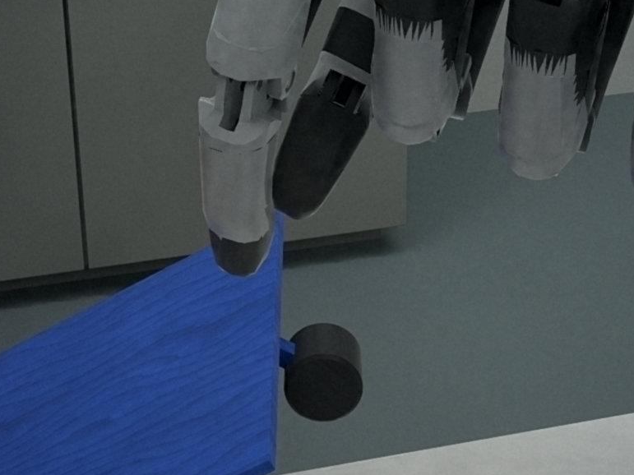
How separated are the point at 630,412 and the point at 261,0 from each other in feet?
6.112

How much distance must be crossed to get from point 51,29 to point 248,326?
5.830ft

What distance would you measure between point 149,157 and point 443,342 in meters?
0.451

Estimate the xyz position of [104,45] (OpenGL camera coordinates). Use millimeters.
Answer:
(-267, 241, -2201)

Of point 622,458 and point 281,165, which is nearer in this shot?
point 281,165

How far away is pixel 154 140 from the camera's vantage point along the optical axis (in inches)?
89.55

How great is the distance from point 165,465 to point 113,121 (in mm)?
1865

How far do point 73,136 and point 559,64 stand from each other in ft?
6.689

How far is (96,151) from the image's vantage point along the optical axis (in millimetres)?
2259

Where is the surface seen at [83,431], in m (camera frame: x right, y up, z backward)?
(-0.059, -0.049, -0.446)

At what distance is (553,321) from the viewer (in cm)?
227.1

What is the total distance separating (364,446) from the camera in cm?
201.1

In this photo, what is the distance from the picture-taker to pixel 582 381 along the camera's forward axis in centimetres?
213.3

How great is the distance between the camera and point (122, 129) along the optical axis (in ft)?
7.401

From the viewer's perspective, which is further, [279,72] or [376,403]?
[376,403]

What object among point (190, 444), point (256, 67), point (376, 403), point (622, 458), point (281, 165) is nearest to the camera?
point (256, 67)

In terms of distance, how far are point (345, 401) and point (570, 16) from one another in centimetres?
20.8

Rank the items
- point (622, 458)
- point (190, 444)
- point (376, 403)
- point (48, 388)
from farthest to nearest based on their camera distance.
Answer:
point (376, 403)
point (622, 458)
point (48, 388)
point (190, 444)

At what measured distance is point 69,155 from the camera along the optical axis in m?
2.251

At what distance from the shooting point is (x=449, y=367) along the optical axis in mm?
2169

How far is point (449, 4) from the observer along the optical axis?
261 millimetres

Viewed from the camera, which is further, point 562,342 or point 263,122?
point 562,342

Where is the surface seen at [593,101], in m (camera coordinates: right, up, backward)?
(0.046, 0.023, -0.290)
